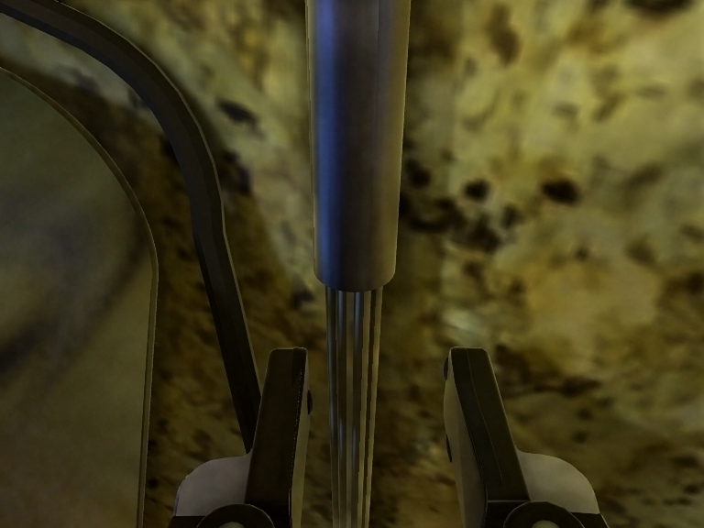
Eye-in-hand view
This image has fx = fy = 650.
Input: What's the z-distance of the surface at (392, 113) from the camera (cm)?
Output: Roughly 11.1 cm from the viewpoint.
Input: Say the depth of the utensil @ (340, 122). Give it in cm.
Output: About 10.9 cm.
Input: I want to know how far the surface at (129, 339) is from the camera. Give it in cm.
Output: Approximately 14.9 cm.
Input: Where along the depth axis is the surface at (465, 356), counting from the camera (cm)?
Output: I'd say 12.6 cm.
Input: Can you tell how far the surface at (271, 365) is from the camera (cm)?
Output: Looks like 12.5 cm.
